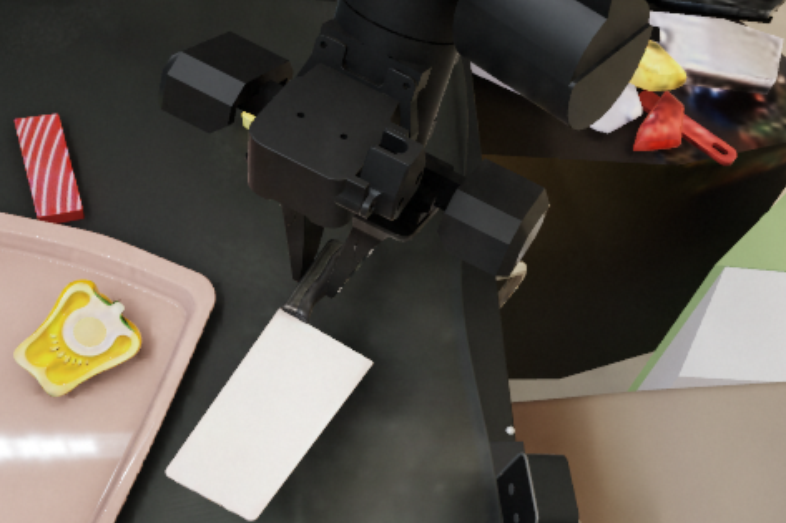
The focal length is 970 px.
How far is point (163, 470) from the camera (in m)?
0.522
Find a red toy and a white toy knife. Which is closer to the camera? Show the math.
Red toy: pixel (650, 136), depth: about 104.1 cm
White toy knife: pixel (283, 397), depth: about 48.8 cm
Comparison: 48.8 < 104.1
Answer: white toy knife
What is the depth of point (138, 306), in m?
0.561
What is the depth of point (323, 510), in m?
0.531
